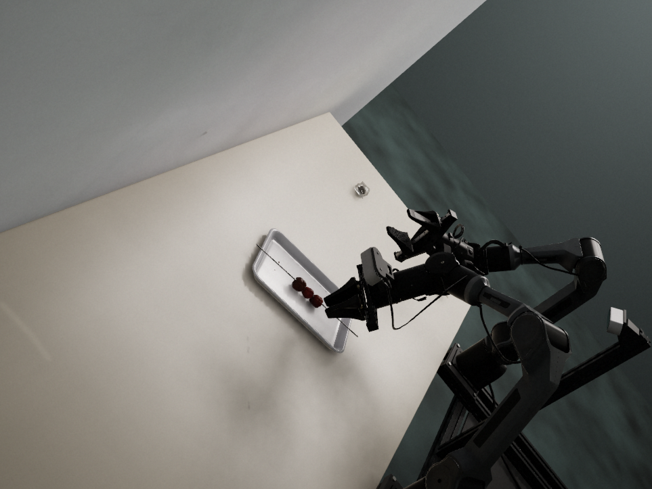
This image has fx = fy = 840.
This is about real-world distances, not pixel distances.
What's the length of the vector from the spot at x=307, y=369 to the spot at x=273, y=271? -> The distance is about 0.22 meters.
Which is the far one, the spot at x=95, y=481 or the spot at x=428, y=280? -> The spot at x=428, y=280 is the more distant one.
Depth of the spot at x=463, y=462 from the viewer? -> About 1.36 meters from the camera.
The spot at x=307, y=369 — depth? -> I'd estimate 1.56 meters.
